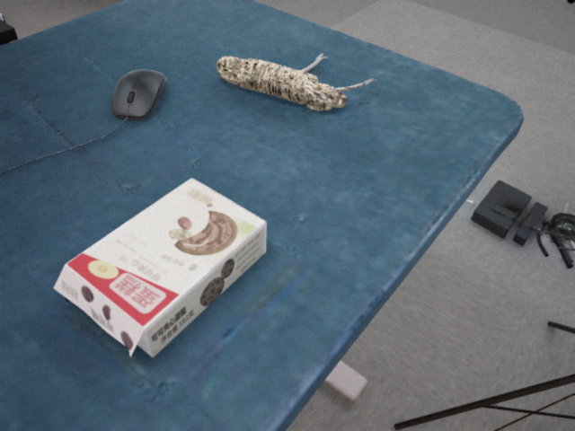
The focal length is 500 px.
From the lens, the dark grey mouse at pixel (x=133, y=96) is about 25.9 inches away.
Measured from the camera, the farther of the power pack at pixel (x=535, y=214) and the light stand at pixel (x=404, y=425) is the power pack.
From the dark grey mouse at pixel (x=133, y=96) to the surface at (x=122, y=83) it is 1.2 inches.
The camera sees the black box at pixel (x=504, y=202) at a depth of 64.1 inches.
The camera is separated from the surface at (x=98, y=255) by 17.3 inches.
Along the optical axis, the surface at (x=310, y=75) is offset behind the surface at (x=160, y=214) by 8.0 inches.
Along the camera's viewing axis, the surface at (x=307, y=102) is 27.0 inches out.
